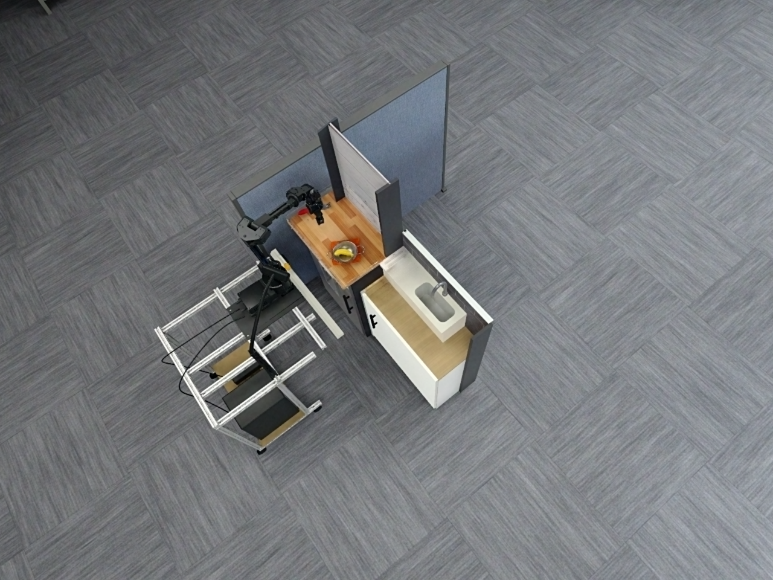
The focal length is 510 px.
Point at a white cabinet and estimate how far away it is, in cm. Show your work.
Position in the image: (414, 365)
Edge pixels: (366, 308), (436, 395)
Apparent size = √((436 − 366)² + (395 − 308)²) = 112 px
Real size ≈ 46.5 cm
Distance from the camera = focal length × real size ÷ apparent size = 510 × 46.5 ÷ 112 = 211.7 cm
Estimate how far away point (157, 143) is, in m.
3.099
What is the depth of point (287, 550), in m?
2.080
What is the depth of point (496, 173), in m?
2.820
